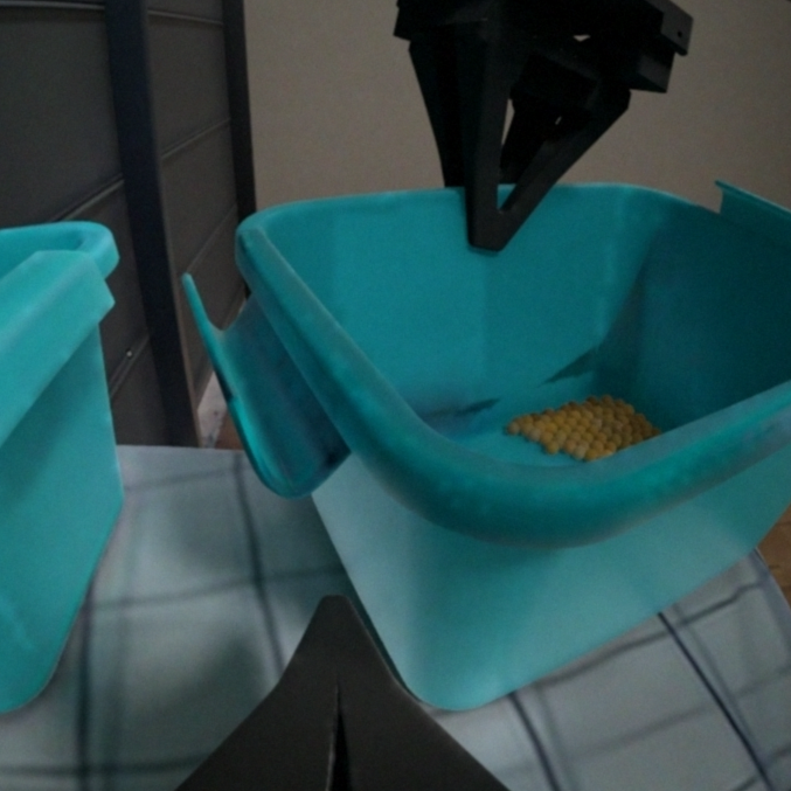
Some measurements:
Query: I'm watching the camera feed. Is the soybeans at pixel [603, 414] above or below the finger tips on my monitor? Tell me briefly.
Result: The soybeans at pixel [603, 414] appears above the finger tips in the camera image.
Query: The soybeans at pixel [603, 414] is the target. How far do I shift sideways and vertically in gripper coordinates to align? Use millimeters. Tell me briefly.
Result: It's 125 mm right and 22 mm down.
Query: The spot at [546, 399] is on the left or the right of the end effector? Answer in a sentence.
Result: Compared with the jaws, the spot at [546, 399] is off to the right.
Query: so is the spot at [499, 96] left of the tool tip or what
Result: no
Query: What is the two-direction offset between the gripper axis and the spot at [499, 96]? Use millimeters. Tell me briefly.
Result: You'd move 52 mm right and 104 mm up.
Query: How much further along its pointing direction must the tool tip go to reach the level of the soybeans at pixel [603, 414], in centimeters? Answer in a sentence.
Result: Along the gripper's pointing direction, the soybeans at pixel [603, 414] lies ahead of the fingertips by 14.2 cm.
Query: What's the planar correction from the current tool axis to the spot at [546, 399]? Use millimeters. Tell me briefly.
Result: The gripper should go 98 mm right and 18 mm down.
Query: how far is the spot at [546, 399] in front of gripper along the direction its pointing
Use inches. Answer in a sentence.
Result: Counting only the direction the gripper points, the spot at [546, 399] is ahead of the jaw tips by 5.8 in.
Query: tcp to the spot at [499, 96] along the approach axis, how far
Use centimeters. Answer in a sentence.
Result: Projected onto the approach axis, the distance from the fingertips to the spot at [499, 96] comes to 10.3 cm.
